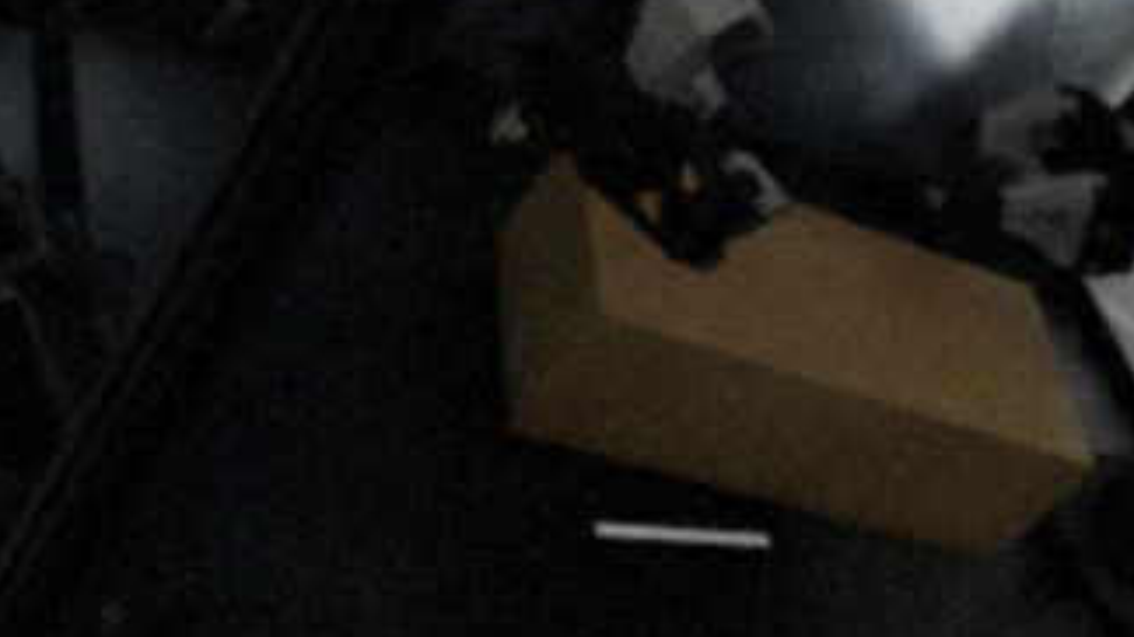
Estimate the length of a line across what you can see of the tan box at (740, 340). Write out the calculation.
True size ≈ 45.2 cm
Opposite edges: (497, 276), (1080, 430)
Size in pixels = √((1080 - 497)² + (430 - 276)²) = 603 px
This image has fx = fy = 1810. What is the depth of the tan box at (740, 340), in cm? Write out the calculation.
Depth = focal length · true size / size in pixels = 1810 · 45.2 / 603 = 135.7 cm
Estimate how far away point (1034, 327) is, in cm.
143.9
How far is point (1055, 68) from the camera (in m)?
1.72
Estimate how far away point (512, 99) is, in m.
0.88
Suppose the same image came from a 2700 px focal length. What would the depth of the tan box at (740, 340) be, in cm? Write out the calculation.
Depth = focal length · true size / size in pixels = 2700 · 45.2 / 603 = 202.4 cm
